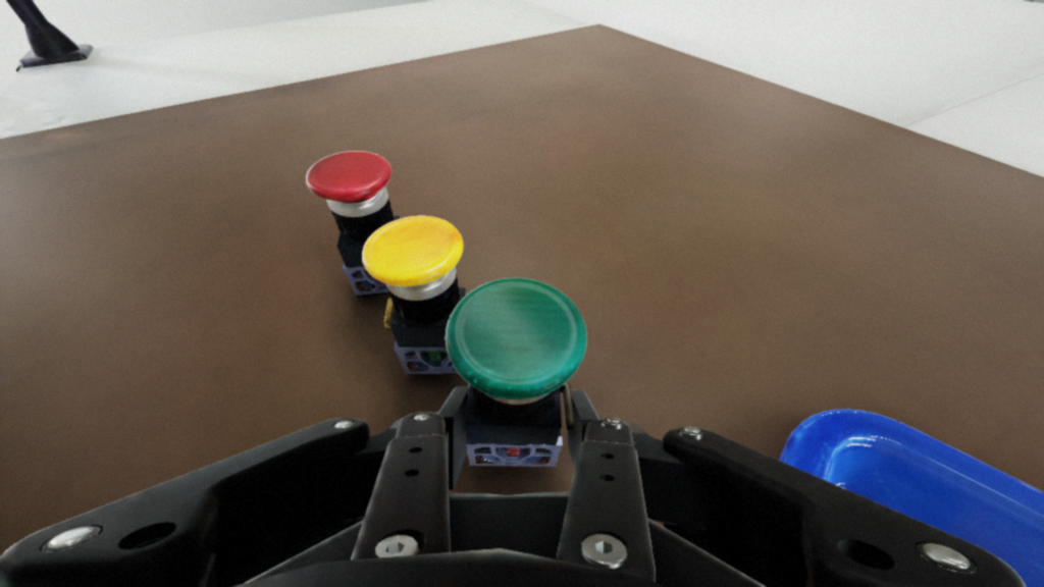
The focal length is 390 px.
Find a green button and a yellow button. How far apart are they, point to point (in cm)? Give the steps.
Green button: pixel (510, 331), depth ≈ 10.5 cm
Yellow button: pixel (415, 247), depth ≈ 14.7 cm
Difference across the image ≈ 4.7 cm
Depth difference = 14.7 − 10.5 = 4.2 cm
Straight-line distance = √(difference across the image² + depth difference²) = √(4.7² + 4.2²) = 6.3 cm
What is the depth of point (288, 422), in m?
0.181
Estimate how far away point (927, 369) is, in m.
0.199
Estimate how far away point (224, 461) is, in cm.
7.7
